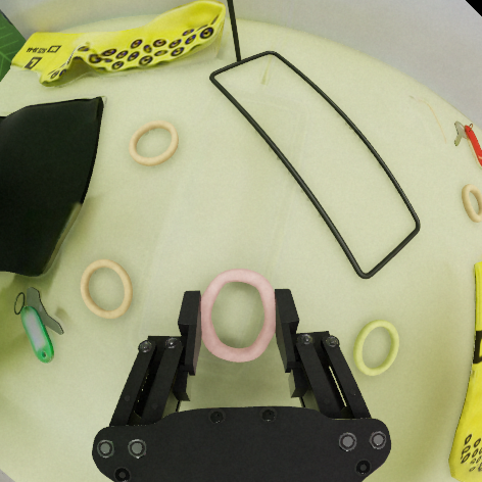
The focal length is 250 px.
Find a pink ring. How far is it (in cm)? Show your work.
Pixel: (270, 320)
Edge pixels: (238, 268), (238, 362)
Apparent span = 362 - 268 = 94 px
True span ≈ 4.3 cm
Distance from the camera = focal length · true span / apparent span = 250 · 4.3 / 94 = 11.4 cm
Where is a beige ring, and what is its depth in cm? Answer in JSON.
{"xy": [175, 142], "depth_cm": 15.3}
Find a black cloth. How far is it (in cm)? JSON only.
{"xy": [6, 203], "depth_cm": 14.0}
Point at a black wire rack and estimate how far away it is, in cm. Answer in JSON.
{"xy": [360, 275], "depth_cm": 14.7}
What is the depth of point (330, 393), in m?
0.07
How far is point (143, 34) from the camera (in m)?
0.16
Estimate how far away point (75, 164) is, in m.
0.15
